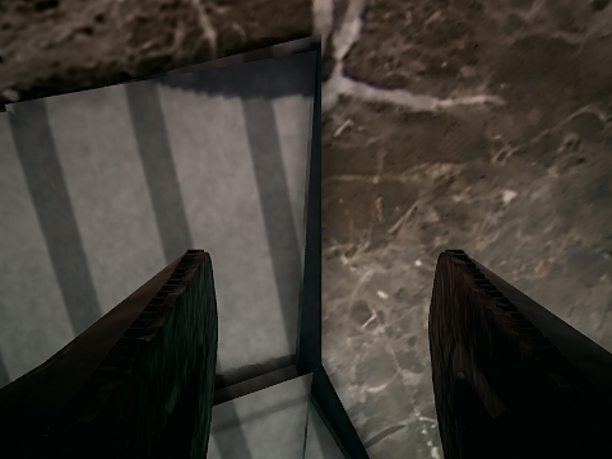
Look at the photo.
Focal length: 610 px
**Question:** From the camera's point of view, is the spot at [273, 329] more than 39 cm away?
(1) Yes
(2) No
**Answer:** (2)

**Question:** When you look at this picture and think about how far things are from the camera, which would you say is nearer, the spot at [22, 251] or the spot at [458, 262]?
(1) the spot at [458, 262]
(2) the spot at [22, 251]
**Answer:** (1)

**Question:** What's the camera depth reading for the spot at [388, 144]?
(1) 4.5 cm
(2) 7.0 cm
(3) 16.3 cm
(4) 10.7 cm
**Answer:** (3)

